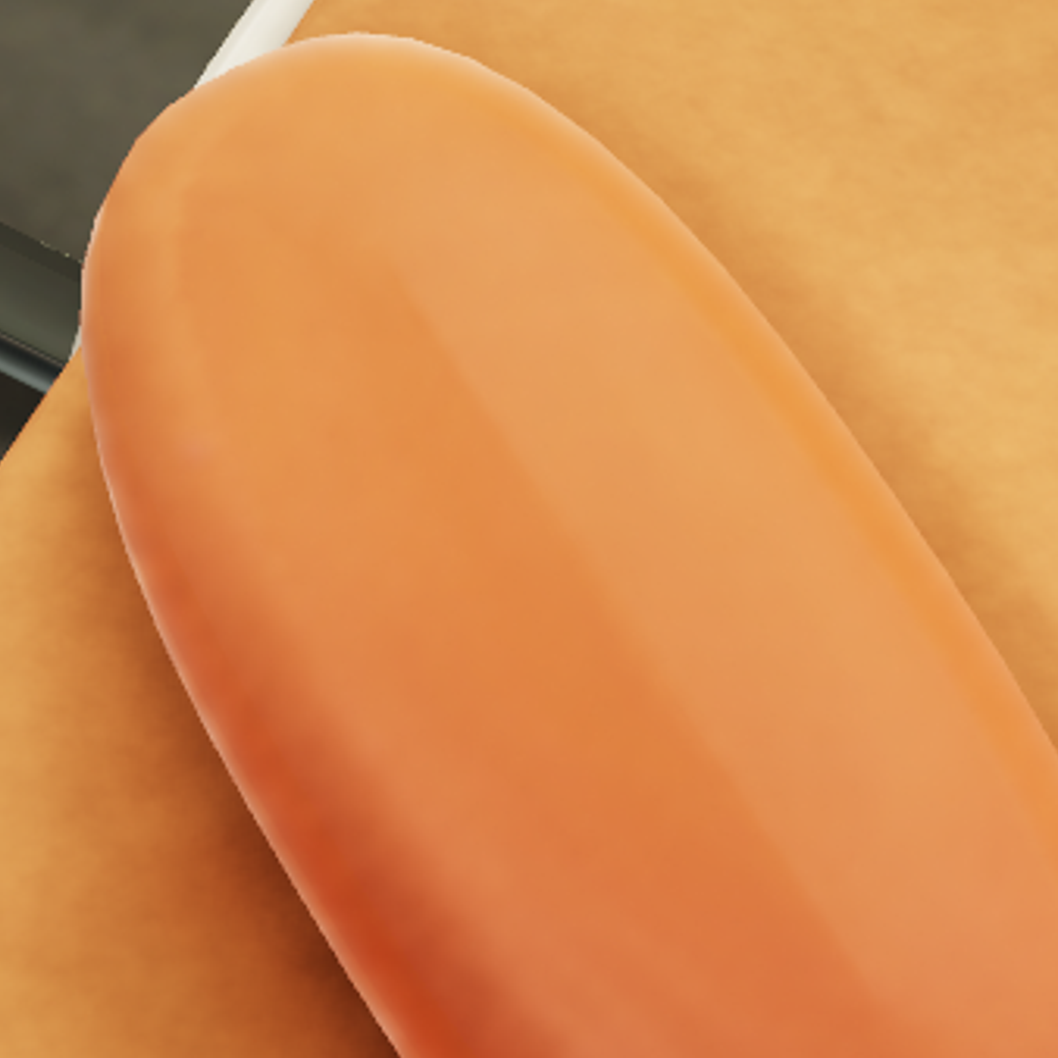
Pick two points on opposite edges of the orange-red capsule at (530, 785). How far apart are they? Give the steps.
True span ≈ 3.9 cm
Endpoints: (316, 922), (923, 536)
Apparent span = √((923 − 316)² + (922 − 536)²) = 719 px
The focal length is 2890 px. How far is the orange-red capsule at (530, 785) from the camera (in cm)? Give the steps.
Depth = focal length × true span / apparent span = 2890 × 3.9 / 719 = 15.7 cm
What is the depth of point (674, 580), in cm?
15.3
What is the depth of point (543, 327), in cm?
15.8
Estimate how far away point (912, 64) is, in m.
0.190
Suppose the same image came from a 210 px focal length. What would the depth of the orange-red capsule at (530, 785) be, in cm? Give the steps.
Depth = focal length × true span / apparent span = 210 × 3.9 / 719 = 1.1 cm
